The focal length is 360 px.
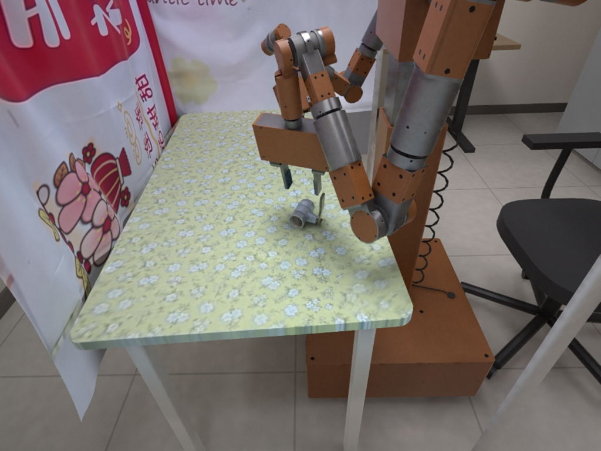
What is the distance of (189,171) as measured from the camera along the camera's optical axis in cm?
103.7

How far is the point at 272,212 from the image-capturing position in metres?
0.865

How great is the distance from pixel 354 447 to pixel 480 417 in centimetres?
44.5

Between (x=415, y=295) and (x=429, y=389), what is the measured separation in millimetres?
300

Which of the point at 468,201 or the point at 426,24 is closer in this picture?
the point at 426,24

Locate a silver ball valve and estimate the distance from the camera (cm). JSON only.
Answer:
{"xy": [304, 208], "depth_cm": 81.2}

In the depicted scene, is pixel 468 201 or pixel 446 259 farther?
pixel 468 201

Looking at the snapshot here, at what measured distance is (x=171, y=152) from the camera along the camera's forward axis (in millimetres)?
1133

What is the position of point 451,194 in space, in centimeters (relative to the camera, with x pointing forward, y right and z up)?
(221.0, 92.9, 18.9)

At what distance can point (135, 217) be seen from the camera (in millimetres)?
867

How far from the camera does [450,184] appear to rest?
7.562 ft

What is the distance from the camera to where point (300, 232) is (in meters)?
0.803

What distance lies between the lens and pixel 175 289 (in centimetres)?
68.1

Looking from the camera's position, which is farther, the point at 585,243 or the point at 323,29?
the point at 585,243

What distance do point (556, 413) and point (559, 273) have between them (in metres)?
0.518

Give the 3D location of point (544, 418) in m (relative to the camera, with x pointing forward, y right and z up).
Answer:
(1.176, 0.797, -0.632)

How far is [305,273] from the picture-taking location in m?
0.704

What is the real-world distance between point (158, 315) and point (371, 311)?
37.3 cm
